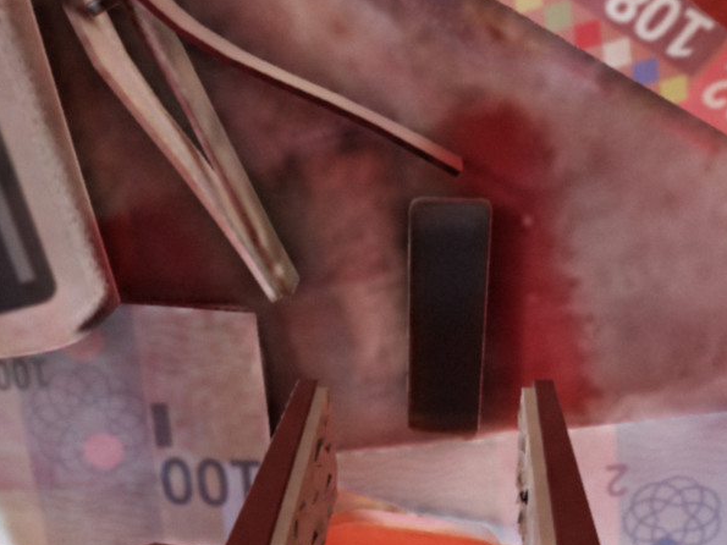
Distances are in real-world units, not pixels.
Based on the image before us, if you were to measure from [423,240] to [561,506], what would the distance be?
2.77 inches

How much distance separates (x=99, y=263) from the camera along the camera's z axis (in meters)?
0.164

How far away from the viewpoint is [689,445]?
0.176 m

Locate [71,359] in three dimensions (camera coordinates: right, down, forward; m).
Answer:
(-0.065, 0.020, 0.187)

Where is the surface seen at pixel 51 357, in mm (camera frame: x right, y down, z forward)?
(-69, 19, 187)

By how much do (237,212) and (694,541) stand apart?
0.134 metres

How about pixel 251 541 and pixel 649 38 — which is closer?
pixel 251 541

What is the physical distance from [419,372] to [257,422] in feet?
0.131

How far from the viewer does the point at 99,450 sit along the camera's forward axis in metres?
0.193

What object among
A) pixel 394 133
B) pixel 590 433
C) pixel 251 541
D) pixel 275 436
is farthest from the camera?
pixel 590 433

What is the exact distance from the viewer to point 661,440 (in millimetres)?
177

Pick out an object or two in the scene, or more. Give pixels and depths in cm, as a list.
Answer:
- nail clipper (155, 32): 15.2 cm
- small black block (441, 341): 17.1 cm

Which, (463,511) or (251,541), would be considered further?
(463,511)

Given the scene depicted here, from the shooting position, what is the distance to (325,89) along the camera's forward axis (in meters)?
0.157

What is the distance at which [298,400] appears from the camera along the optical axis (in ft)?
0.446

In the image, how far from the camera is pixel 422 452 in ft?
0.615

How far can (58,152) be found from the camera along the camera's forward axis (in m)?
0.154
